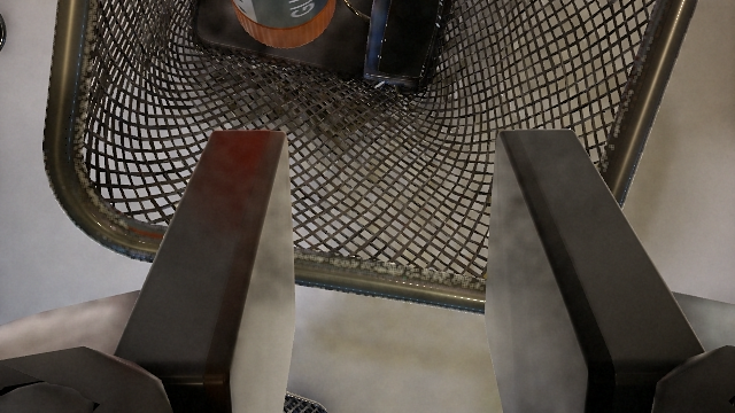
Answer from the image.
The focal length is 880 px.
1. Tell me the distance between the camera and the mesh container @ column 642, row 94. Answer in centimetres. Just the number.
14.7
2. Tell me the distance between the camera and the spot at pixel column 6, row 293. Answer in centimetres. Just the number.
26.4
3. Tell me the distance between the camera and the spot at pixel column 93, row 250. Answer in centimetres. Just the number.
26.2
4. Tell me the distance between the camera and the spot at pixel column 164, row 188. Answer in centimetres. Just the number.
25.8
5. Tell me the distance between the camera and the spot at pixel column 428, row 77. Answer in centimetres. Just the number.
25.0
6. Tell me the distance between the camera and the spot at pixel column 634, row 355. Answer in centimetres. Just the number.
4.7
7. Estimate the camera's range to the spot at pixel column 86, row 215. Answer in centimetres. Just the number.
14.3
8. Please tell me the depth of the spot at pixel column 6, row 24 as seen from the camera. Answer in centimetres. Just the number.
23.6
